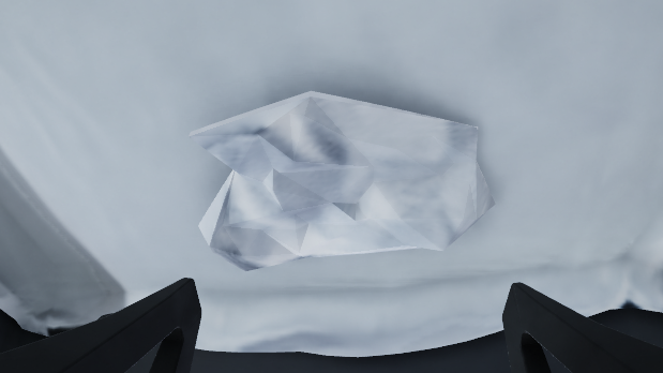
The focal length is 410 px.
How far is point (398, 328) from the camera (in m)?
0.185
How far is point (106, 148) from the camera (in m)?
0.134
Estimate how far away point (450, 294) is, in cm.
18.8
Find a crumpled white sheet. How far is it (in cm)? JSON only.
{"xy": [331, 167], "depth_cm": 11.9}
